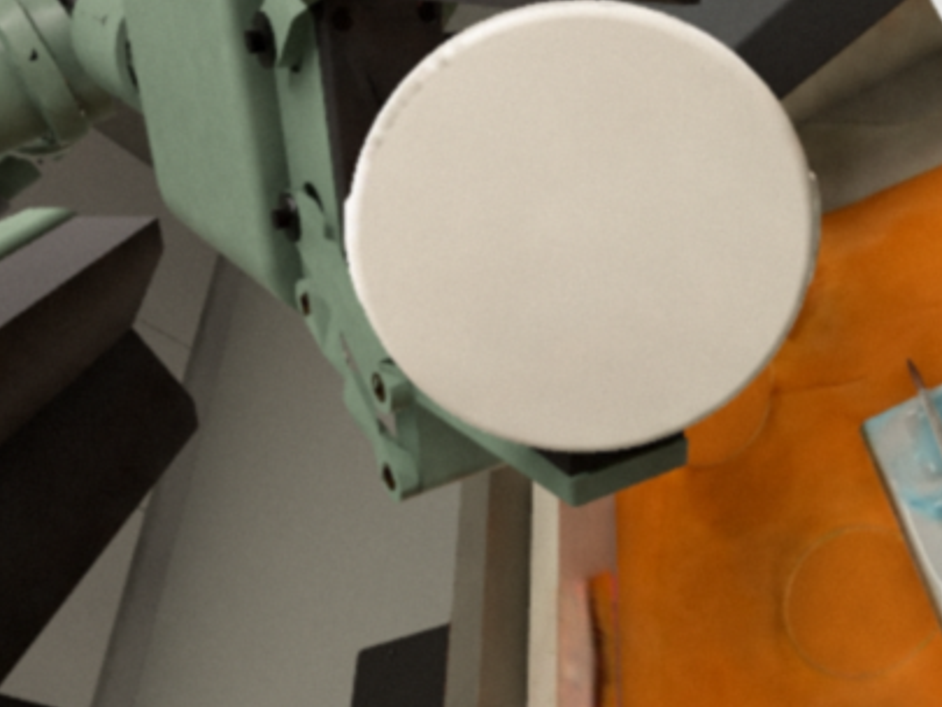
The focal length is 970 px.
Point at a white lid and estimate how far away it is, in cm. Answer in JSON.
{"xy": [615, 277], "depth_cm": 12.1}
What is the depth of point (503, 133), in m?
0.113
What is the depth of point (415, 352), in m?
0.125
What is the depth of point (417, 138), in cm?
11.4
